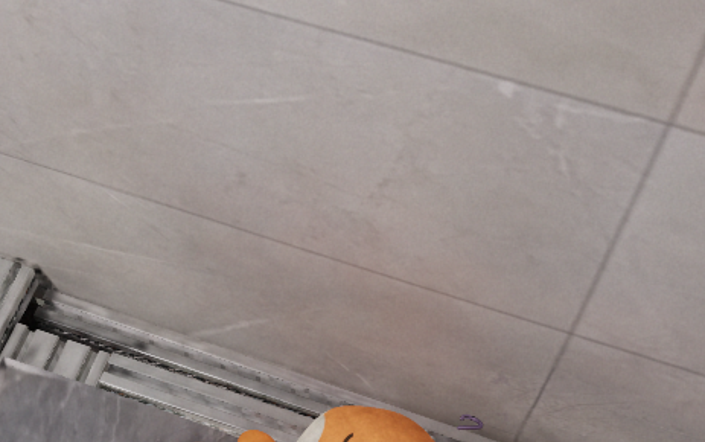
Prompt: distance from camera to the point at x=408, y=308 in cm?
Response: Around 89.5 cm.

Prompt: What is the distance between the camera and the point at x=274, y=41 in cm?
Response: Around 67.6 cm.

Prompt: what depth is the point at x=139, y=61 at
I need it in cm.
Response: Around 73.5 cm.

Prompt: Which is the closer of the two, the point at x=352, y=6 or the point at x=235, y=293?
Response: The point at x=352, y=6.

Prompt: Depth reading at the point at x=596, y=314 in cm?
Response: Around 81.5 cm.

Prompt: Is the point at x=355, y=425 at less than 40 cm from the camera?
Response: No.

